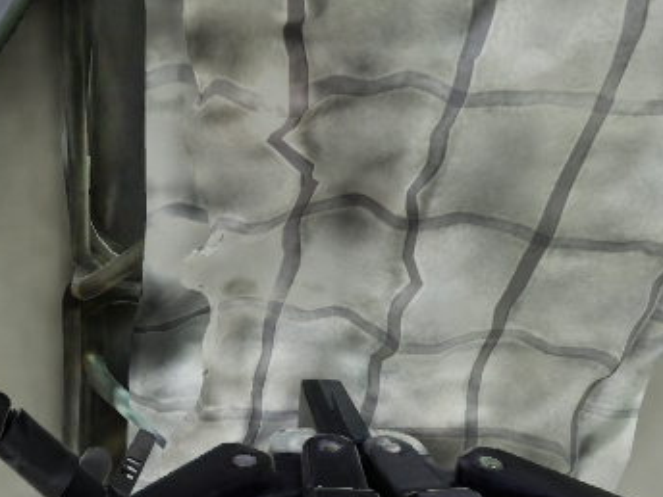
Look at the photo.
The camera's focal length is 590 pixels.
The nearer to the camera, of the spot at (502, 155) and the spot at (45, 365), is the spot at (502, 155).
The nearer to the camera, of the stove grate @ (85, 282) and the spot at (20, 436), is the spot at (20, 436).
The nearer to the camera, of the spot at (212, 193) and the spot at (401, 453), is the spot at (401, 453).
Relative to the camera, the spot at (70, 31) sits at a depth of 177 millimeters.
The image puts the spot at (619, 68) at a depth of 168 millimeters.
